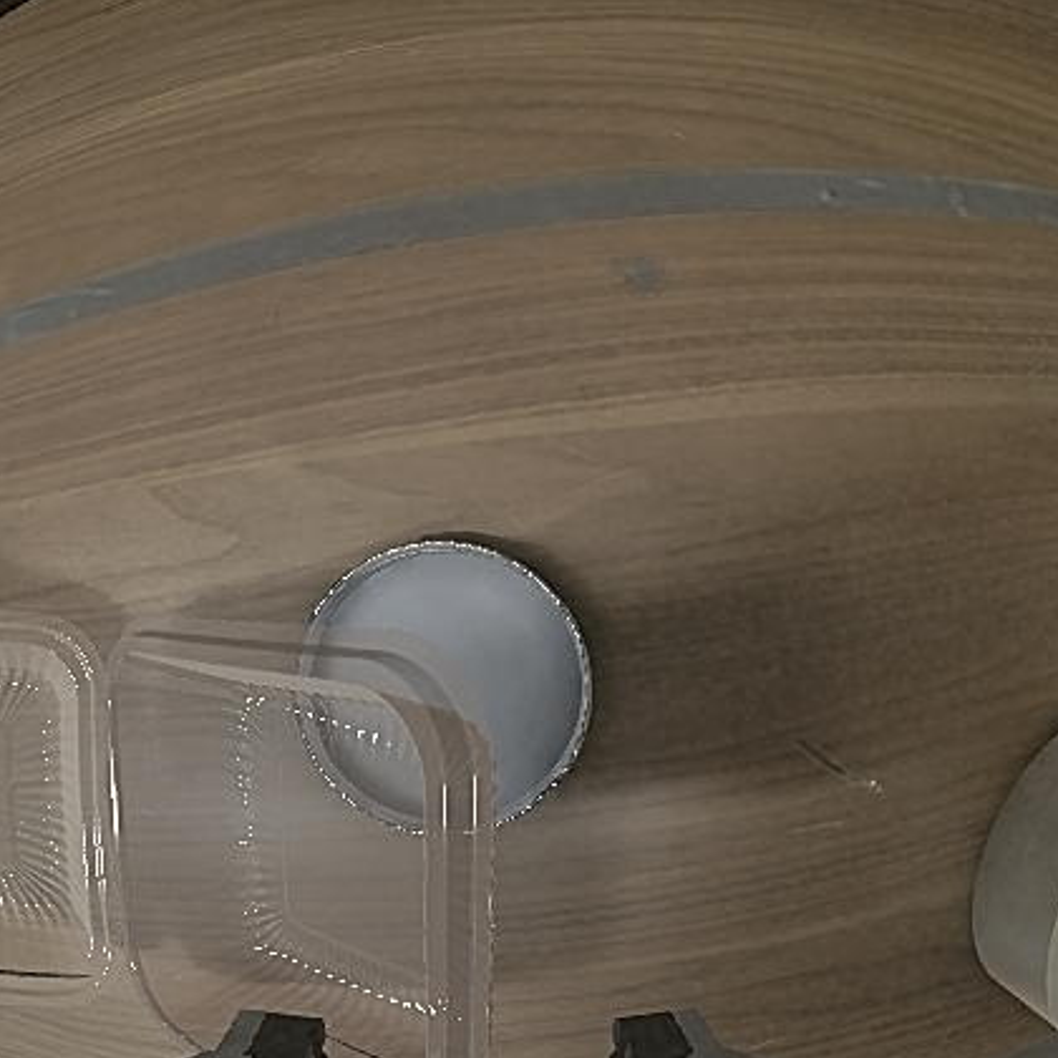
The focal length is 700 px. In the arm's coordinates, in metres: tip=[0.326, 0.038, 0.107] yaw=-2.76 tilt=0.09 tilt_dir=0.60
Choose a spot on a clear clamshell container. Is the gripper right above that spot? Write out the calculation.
Clear clamshell container: at (31, 850)
Going straight down, the gripper lands at: (472, 1024)
Gap right in the picture ~ -0.169 m
Gap up in the picture ~ -0.013 m, ignoring height (the point only appears above the landing spot because of the viewpoint)
Picture right, in the arm's axes = (cos(yaw), sin(yaw)) = (cos(-2.76), sin(-2.76)) = (-0.928, -0.372)
Picture up, in the arm's axes = (-sin(yaw), cos(yaw)) = (0.372, -0.928)
Move = gap right * picture right + gap up * picture up = -0.169 * (-0.928, -0.372) + (-0.013) * (0.372, -0.928) = (0.152, 0.075) m
Goal = tip + move = (0.326, 0.038) + (0.152, 0.075) = (0.478, 0.113) m
Length of the move = sqrt(0.152**2 + 0.075**2) = 0.169 m
Lined up (within 0.02 m)? 0.169 >= 0.02, so no
